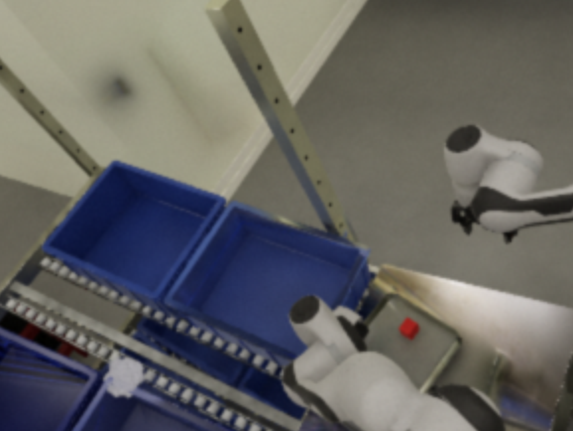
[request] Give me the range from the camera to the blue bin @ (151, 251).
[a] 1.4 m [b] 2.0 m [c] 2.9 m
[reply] [b] 2.0 m
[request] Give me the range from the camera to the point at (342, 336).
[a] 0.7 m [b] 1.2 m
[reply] [b] 1.2 m
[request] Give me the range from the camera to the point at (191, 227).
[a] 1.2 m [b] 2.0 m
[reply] [b] 2.0 m
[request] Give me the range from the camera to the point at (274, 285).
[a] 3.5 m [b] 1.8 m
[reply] [b] 1.8 m
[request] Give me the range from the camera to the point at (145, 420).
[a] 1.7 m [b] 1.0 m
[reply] [a] 1.7 m
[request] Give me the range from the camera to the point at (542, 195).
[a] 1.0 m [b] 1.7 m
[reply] [a] 1.0 m
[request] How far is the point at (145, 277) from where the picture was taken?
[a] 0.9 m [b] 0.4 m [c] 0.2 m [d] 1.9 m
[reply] [d] 1.9 m
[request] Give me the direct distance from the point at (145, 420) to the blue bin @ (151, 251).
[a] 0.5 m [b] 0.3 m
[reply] [a] 0.5 m
